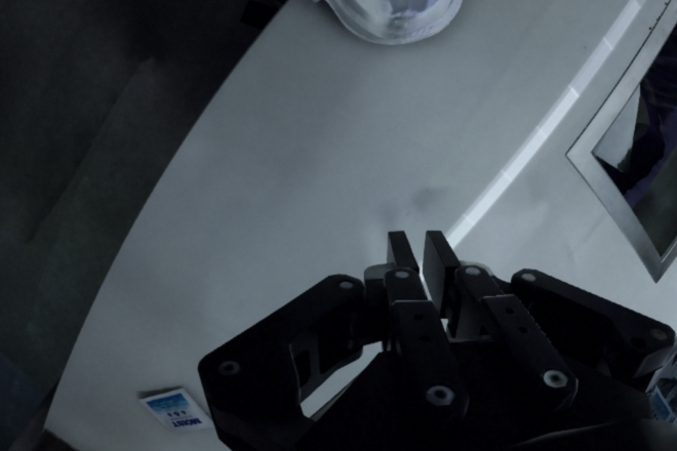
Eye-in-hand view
forward gap from fingertips along the tool axis to the surface at (485,232) = 8.1 cm
forward reach from the jaw tips to the surface at (145,206) = 7.1 cm
the surface at (485,232) lateral position vs fingertips = 6.7 cm to the right
the surface at (145,206) left/right of gripper = left
